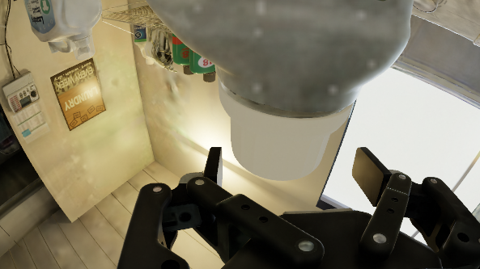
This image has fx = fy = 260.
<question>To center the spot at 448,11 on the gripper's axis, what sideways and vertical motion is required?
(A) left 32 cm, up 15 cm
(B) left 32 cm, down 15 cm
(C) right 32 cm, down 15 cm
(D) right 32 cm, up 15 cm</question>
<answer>D</answer>
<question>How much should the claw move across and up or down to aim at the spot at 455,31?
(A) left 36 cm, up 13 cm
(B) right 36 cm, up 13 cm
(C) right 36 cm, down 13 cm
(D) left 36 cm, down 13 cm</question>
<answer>B</answer>
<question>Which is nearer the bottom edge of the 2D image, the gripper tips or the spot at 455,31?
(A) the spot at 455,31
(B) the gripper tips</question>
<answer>B</answer>
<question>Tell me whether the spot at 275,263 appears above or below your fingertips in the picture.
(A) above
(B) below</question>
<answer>B</answer>
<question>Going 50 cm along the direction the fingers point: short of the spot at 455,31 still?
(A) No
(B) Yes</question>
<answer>A</answer>
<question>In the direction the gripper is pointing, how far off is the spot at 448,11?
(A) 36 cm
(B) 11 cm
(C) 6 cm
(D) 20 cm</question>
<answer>D</answer>
